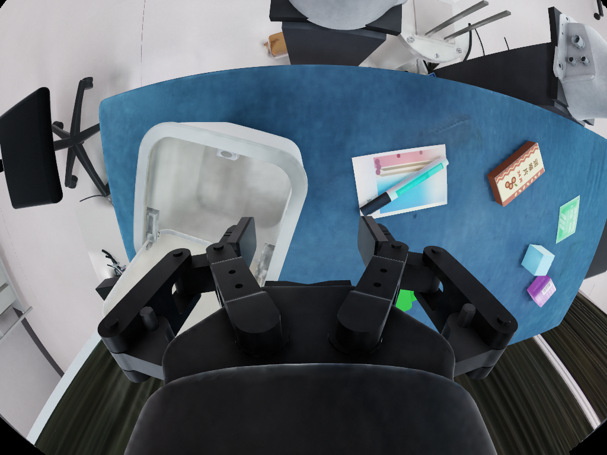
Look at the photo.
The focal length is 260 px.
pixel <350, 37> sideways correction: 6.0 centimetres to the right.
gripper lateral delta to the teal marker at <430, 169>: 17.3 centimetres to the right.
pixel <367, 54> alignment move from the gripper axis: 10.4 centimetres to the right, 18.7 centimetres up.
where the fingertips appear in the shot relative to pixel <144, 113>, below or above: Below.
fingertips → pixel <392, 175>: 23.7 centimetres.
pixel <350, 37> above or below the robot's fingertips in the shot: Above.
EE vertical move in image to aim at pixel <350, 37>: Up.
